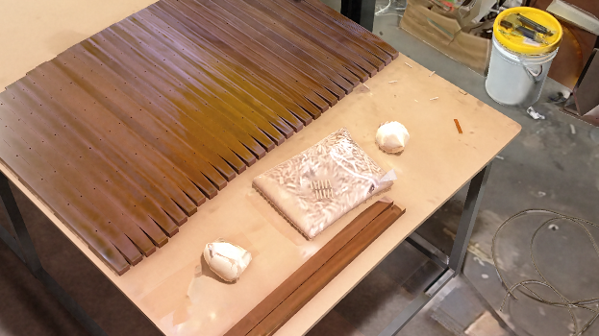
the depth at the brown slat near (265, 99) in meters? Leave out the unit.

2.56

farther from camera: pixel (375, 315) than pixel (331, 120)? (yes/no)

Yes.

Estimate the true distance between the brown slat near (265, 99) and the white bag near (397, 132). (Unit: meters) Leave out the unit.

0.45

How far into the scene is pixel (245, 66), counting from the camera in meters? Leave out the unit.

2.66

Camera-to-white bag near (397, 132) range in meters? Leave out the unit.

2.39

